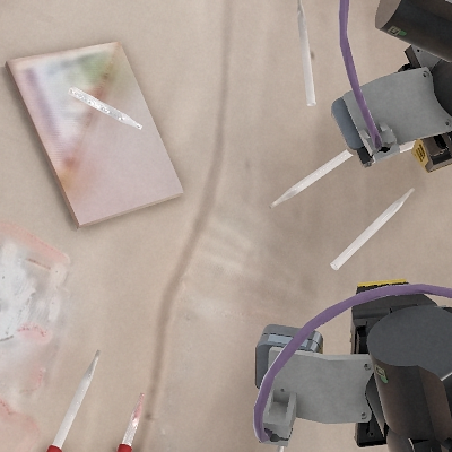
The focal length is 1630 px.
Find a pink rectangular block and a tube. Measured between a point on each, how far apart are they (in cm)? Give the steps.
Pink rectangular block: pixel (111, 149), depth ≈ 123.7 cm
Tube: pixel (305, 38), depth ≈ 132.0 cm
Difference across the image ≈ 17.8 cm
Depth difference = 132.0 − 123.7 = 8.3 cm
Straight-line distance = √(difference across the image² + depth difference²) = √(17.8² + 8.3²) = 19.6 cm
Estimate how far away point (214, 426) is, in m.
1.20
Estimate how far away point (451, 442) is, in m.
0.96
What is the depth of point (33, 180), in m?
1.22
